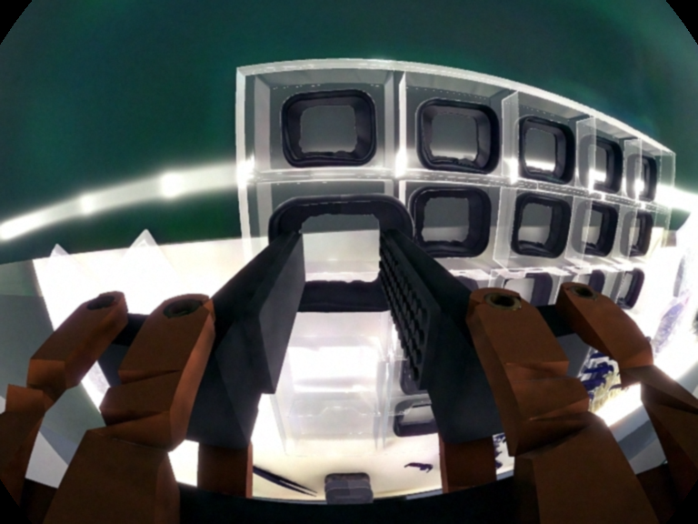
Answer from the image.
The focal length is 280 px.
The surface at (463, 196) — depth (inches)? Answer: 6.6 in from the camera.
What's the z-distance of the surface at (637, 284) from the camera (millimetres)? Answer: Roughly 196 mm from the viewpoint.
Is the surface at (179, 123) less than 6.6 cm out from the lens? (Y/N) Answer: N.
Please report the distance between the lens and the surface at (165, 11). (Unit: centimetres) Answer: I'd say 11.9 cm.
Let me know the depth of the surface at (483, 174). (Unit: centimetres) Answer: About 15.4 cm from the camera.
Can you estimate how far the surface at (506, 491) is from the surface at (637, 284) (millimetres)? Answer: Estimated: 356 mm.
